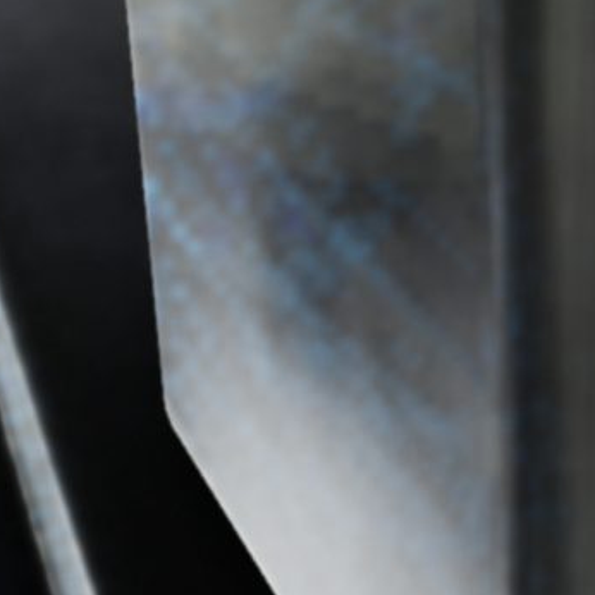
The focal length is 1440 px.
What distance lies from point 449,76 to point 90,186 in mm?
187

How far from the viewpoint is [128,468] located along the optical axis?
0.21 metres

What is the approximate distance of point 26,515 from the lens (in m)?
0.26

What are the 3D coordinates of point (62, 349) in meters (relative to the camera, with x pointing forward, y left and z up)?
(0.234, 0.037, -0.008)

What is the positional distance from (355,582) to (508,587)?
34mm

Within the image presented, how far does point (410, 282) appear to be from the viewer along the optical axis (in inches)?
4.08

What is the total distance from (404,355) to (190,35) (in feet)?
0.19

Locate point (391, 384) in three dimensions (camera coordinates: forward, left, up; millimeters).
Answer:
(111, -7, -7)

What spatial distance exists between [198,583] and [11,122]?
12.4 centimetres

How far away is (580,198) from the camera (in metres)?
0.08

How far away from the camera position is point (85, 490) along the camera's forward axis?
0.21 meters

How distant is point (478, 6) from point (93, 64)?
0.23 metres

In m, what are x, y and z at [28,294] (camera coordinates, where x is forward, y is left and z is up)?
(0.245, 0.045, 0.001)

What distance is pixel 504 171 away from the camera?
0.282ft

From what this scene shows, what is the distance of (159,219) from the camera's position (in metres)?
0.18

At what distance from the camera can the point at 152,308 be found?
0.797ft

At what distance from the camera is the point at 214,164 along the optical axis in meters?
0.15

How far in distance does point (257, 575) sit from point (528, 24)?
0.429 ft
